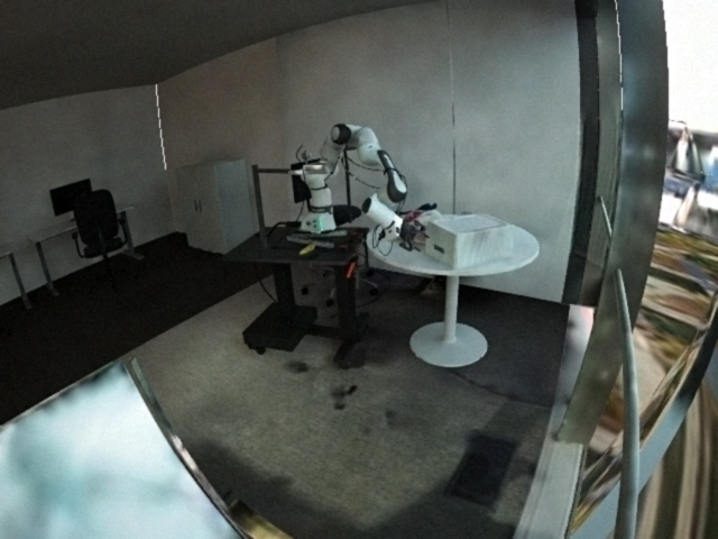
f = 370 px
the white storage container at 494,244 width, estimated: 45 centimetres.
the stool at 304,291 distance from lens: 316 centimetres.
